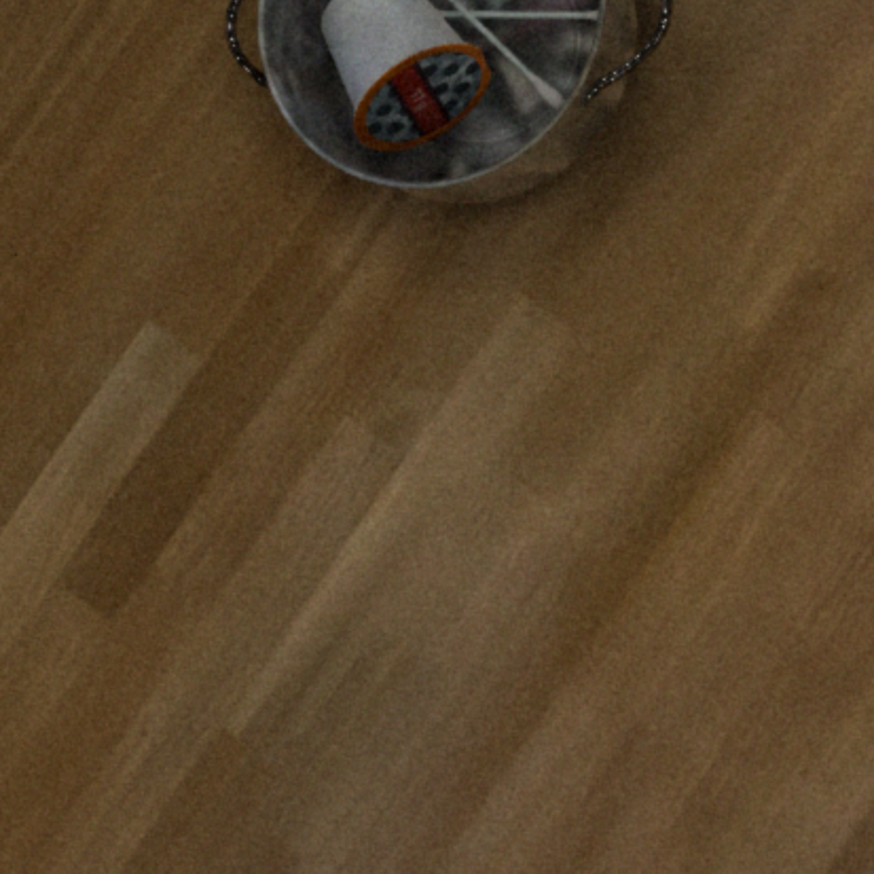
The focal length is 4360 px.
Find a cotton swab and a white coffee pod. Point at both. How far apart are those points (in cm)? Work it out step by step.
Cotton swab: at (551, 100), depth ≈ 145.4 cm
White coffee pod: at (426, 66), depth ≈ 143.4 cm
Offset in the image plane ≈ 4.3 cm
Depth offset = 145.4 - 143.4 = 2.0 cm
Straight-line distance = √(offset in the image plane² + depth offset²) = √(4.3² + 2.0²) = 4.7 cm
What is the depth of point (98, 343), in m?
1.507
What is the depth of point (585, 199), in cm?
145.2
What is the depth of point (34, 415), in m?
1.512
